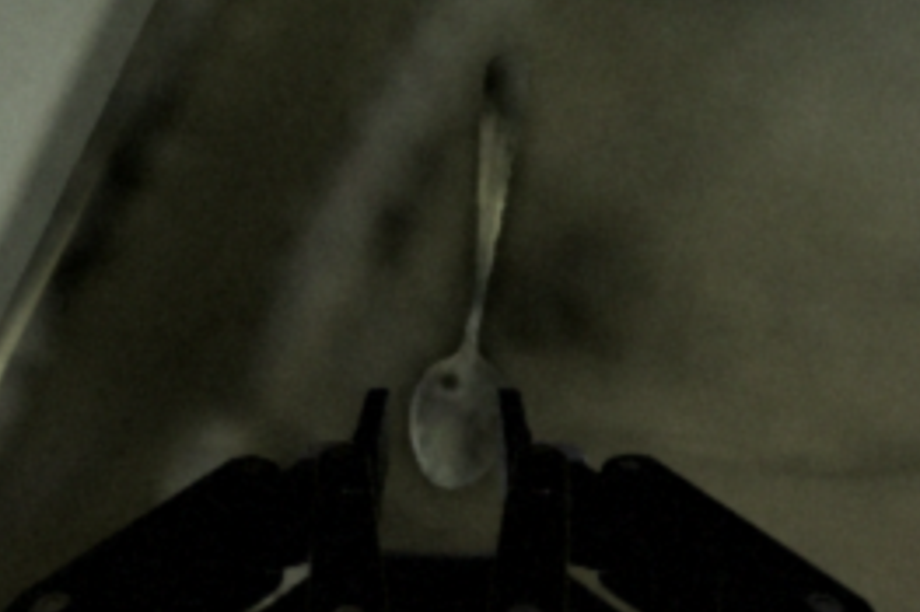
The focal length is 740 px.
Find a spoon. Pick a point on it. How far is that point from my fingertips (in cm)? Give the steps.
Where the fingertips would meet: pixel (442, 424), depth ≈ 20.9 cm
Spoon: pixel (442, 445), depth ≈ 26.8 cm
Forward = object depth - fingertip depth = 26.8 - 20.9 = 5.9 cm
Right of the fingertips ≈ 0.0 cm
Down from the fingertips ≈ 2.6 cm
Total distance = √(forward² + right² + down²) = √(5.9² + 0.0² + 2.6²) = 6.4 cm
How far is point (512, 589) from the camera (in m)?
0.11
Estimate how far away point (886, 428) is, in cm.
24.8
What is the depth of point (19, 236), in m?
0.14
